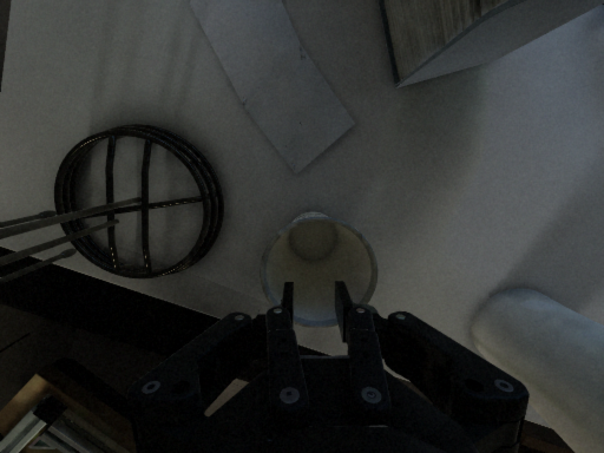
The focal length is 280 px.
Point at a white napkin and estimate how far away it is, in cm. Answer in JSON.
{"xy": [289, 116], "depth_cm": 29.3}
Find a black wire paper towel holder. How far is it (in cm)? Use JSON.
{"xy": [66, 177], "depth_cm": 29.0}
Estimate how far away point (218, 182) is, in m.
0.30
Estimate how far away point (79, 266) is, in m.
0.33
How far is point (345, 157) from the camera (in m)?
0.30
